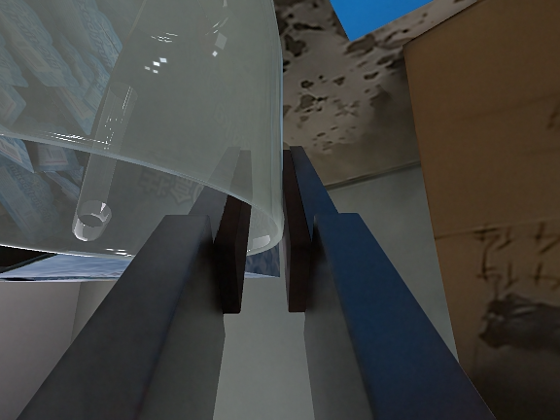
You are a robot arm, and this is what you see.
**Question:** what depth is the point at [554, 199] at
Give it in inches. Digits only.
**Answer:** 10

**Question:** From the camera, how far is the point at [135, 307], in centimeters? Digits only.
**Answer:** 2

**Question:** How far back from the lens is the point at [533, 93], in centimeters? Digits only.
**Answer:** 29

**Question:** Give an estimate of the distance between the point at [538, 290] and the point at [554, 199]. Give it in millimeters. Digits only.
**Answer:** 85

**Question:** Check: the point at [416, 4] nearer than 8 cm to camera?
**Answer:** Nope.

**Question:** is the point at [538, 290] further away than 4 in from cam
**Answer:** Yep.

